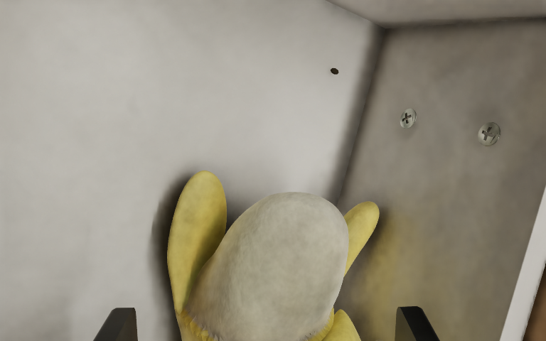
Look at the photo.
What's the distance to point column 68, row 336 from the camera position? Measure in centimeters.

about 18.8 cm

Judging from the image, how far is point column 466, row 58 from point column 106, row 182? Measure in centimeters.

about 14.0 cm

which one closer to camera, point column 39, row 20 or point column 466, row 58?

point column 39, row 20

is point column 371, row 199 nearer to camera compared to point column 106, row 182

no

